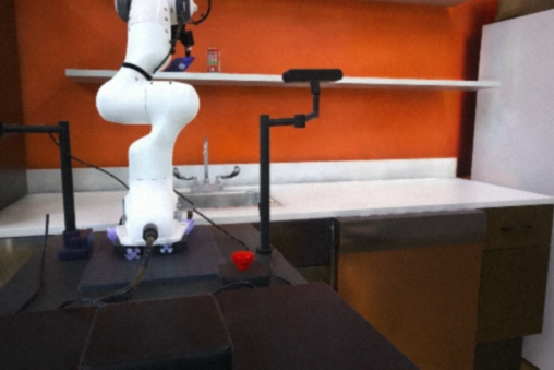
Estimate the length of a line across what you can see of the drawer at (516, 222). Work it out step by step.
True span ≈ 17.8 cm
Opposite edges: (515, 206), (518, 247)
Span in the image = √((518 − 515)² + (247 − 206)²) = 41 px
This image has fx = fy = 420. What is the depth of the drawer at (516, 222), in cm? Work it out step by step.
Depth = focal length × true span / span in the image = 420 × 17.8 / 41 = 182.3 cm
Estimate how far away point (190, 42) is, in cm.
168.5
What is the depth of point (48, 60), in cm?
179.1
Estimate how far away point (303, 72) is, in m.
1.06
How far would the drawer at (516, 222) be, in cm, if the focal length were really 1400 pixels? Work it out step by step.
Depth = focal length × true span / span in the image = 1400 × 17.8 / 41 = 607.8 cm
